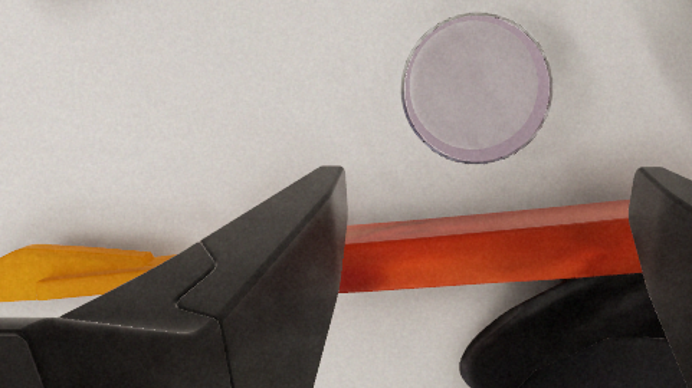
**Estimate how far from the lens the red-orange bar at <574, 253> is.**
143 mm

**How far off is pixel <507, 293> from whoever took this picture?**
170 mm

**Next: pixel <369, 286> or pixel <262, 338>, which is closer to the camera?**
pixel <262, 338>

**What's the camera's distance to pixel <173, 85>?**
170 mm

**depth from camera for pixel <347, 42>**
161 mm

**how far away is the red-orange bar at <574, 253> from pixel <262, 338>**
95 mm

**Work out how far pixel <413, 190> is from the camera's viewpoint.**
167 mm

